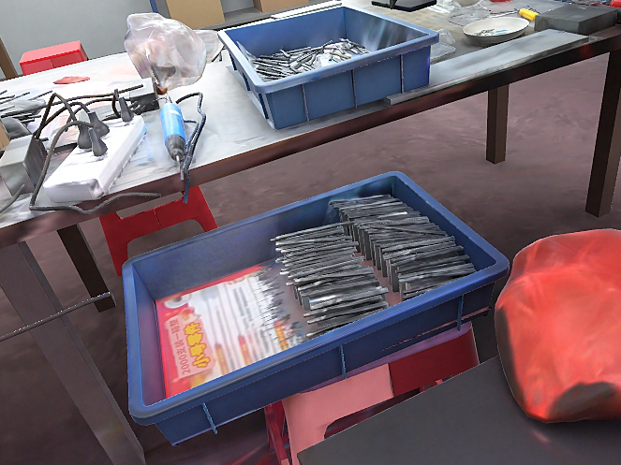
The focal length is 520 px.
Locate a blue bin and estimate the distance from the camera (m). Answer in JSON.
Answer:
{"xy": [350, 85], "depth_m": 0.780}

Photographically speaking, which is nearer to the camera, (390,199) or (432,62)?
(390,199)

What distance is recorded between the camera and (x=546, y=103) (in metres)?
2.284

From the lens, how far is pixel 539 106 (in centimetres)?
227.0

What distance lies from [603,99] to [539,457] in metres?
1.240

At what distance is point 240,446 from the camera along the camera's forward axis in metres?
1.078

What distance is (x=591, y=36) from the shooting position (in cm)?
93.4

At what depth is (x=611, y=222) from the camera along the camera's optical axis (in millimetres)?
1503

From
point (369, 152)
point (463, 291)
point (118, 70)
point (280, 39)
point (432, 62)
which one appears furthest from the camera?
point (369, 152)

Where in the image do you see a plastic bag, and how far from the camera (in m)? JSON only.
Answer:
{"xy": [181, 65], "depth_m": 1.027}

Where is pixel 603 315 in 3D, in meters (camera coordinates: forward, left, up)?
(0.462, -0.264, -0.075)

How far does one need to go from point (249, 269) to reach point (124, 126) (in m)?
0.296

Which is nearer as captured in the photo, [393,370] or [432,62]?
[393,370]

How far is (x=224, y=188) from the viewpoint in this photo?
208.4 cm

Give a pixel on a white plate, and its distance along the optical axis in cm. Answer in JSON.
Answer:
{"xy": [514, 26], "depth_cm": 102.4}

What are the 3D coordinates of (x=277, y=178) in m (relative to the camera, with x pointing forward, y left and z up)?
(2.086, 0.129, 0.215)

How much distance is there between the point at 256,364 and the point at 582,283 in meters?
0.332

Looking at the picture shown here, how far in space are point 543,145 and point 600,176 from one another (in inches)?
20.67

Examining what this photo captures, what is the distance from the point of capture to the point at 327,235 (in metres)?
0.749

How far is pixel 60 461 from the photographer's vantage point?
1.124 m

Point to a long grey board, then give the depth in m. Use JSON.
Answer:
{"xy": [454, 73], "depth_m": 0.851}
